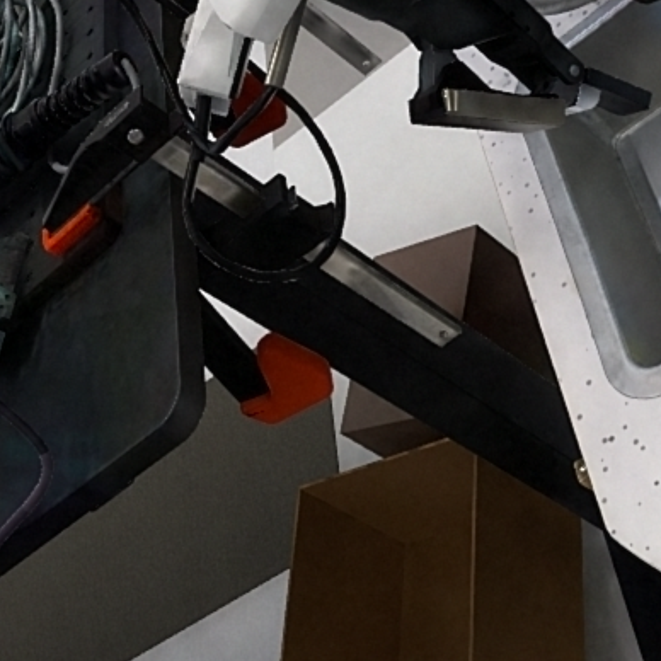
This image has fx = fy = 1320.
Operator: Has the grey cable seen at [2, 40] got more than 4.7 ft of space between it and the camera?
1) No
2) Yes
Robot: 1
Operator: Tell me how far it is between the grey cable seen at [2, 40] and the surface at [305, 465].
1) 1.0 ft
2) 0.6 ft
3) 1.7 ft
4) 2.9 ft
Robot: 4
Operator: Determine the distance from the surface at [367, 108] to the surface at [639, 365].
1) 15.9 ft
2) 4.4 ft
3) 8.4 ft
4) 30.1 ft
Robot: 2
